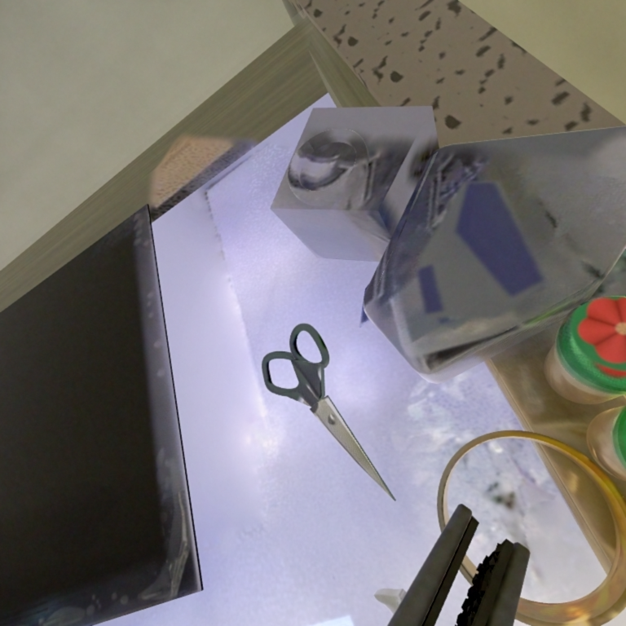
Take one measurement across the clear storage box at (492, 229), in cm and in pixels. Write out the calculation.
Physical size ≈ 12.7 cm
Edges: (483, 141), (505, 350)
Apparent size = √((505 − 483)² + (350 − 141)²) = 210 px
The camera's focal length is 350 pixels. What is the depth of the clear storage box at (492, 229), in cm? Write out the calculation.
Depth = focal length × physical size / apparent size = 350 × 12.7 / 210 = 21.2 cm
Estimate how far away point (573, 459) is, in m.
0.183
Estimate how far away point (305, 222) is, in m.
0.241
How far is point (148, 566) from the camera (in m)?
0.278
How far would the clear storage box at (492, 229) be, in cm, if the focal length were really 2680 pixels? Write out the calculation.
Depth = focal length × physical size / apparent size = 2680 × 12.7 / 210 = 162.1 cm
